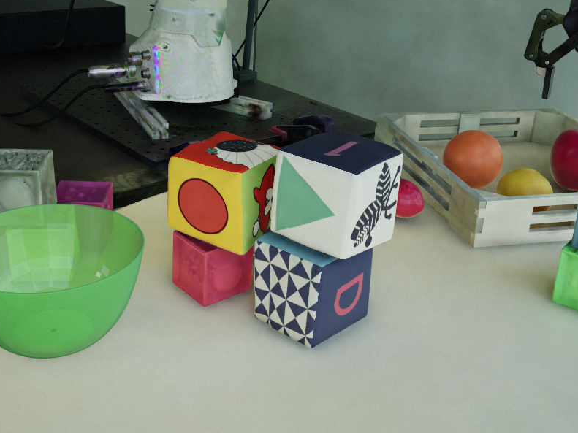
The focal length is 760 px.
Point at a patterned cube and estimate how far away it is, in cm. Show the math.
Location: (326, 214)
Edges: (273, 186), (396, 203)
Size in pixels = √((396 - 273)² + (203 - 186)²) = 124 px
Physical size ≈ 10.3 cm
Depth = focal length · physical size / size in pixels = 760 · 10.3 / 124 = 63.1 cm
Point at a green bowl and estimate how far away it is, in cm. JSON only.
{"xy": [23, 263], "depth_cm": 67.0}
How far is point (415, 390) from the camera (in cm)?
58.8
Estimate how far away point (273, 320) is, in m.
0.652
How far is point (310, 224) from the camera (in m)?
0.608
